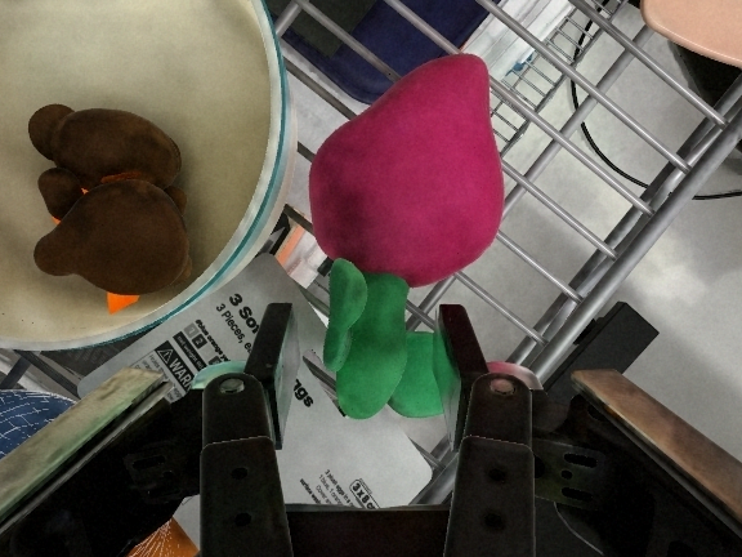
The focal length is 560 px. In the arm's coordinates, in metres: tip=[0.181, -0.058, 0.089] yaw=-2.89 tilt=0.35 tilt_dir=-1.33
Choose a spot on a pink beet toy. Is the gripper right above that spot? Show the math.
Pink beet toy: pixel (403, 175)
Where the gripper would land: (365, 322)
Error right in the image: about 0.010 m
Error up in the image: about 0.044 m
Image right, in the arm's axes = (cos(yaw), sin(yaw)) = (cos(-2.89), sin(-2.89)) = (-0.969, -0.249)
Image up, in the arm's axes = (-sin(yaw), cos(yaw)) = (0.249, -0.969)
Move = error right * image right + error up * image up = 0.010 * (-0.969, -0.249) + 0.044 * (0.249, -0.969) = (0.001, -0.045) m
New position = tip + move = (0.181, -0.058) + (0.001, -0.045) = (0.182, -0.103) m
Distance to move = sqrt(0.001^2 + (-0.045)^2) = 0.045 m
Lined up (within 0.02 m)? 0.045 >= 0.02, so no
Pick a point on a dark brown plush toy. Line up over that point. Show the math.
Dark brown plush toy: pixel (104, 234)
Where the gripper would land: (365, 322)
Error right in the image: about -0.074 m
Error up in the image: about 0.028 m
Image right, in the arm's axes = (cos(yaw), sin(yaw)) = (cos(-2.89), sin(-2.89)) = (-0.969, -0.249)
Image up, in the arm's axes = (-sin(yaw), cos(yaw)) = (0.249, -0.969)
Move = error right * image right + error up * image up = -0.074 * (-0.969, -0.249) + 0.028 * (0.249, -0.969) = (0.079, -0.009) m
New position = tip + move = (0.181, -0.058) + (0.079, -0.009) = (0.260, -0.067) m
Distance to move = sqrt(0.079^2 + (-0.009)^2) = 0.080 m
Lined up before the move (within 0.02 m)? 0.080 >= 0.02, so no
